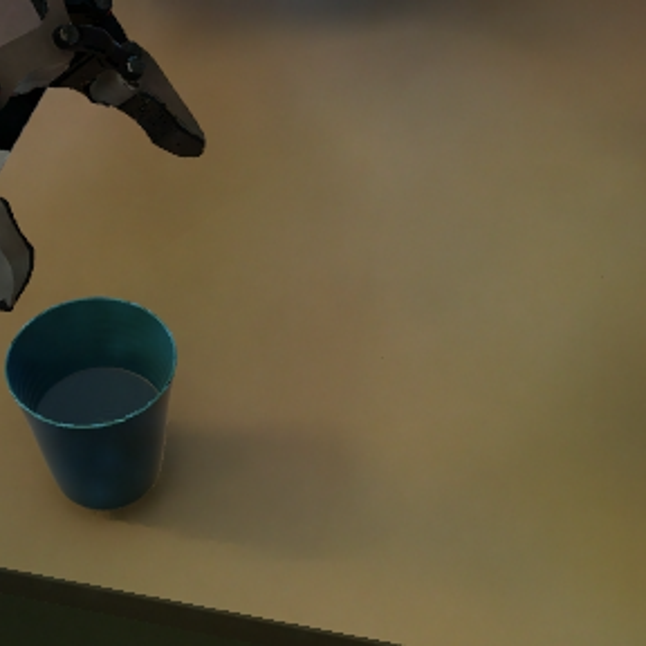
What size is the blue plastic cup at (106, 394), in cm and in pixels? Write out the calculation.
Real size ≈ 10.0 cm
Opposite edges: (62, 303), (152, 488)
Size in the image = √((152 − 62)² + (488 − 303)²) = 206 px
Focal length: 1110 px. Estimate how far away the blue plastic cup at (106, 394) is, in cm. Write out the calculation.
Depth = focal length × real size ÷ size in the image = 1110 × 10.0 ÷ 206 = 53.9 cm
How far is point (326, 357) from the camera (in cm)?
60.6
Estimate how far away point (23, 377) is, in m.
0.520
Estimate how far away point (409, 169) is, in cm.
70.9
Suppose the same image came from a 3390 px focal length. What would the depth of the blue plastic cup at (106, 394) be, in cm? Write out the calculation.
Depth = focal length × real size ÷ size in the image = 3390 × 10.0 ÷ 206 = 164.6 cm
